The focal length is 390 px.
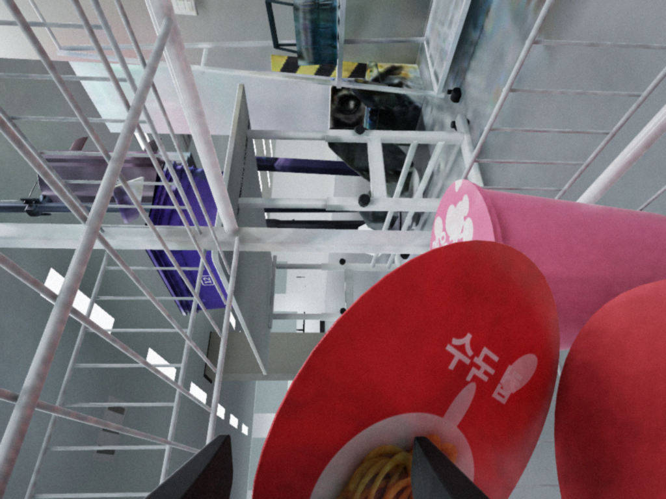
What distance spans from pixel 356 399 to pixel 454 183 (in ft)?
0.592

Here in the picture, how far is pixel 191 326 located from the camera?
0.280 m

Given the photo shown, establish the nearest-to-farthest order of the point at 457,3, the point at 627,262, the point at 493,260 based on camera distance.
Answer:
the point at 493,260
the point at 627,262
the point at 457,3

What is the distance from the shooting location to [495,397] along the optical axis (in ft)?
0.380

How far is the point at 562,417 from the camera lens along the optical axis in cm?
13.0

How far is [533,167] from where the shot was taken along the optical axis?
0.928 meters

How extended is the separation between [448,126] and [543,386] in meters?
1.541

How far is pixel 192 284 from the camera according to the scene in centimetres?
154.1

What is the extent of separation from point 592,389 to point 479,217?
0.101 m

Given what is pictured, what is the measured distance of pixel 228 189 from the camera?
977 millimetres

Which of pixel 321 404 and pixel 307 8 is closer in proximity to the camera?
pixel 321 404

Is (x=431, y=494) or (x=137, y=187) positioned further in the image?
(x=137, y=187)

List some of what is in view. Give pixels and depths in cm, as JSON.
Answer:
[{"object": "white wire rack", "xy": [325, 243], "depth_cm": 30.9}]

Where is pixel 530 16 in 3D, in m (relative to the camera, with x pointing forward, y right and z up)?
(0.952, 0.483, 0.571)

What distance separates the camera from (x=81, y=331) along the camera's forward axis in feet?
0.900

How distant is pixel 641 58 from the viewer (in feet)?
2.049

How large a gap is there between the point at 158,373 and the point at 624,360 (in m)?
0.161

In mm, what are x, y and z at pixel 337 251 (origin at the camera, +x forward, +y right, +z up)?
(318, 4, -2)
